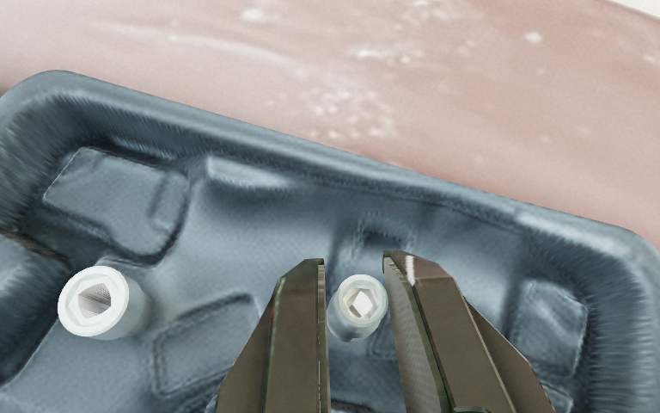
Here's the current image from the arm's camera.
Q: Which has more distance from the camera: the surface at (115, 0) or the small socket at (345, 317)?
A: surface at (115, 0)
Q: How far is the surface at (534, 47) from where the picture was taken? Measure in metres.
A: 0.164
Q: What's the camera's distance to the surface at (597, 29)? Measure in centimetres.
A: 16.7
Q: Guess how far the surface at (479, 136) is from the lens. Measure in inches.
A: 5.9
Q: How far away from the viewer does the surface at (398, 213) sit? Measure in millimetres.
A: 122
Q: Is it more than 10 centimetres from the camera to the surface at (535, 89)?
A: yes
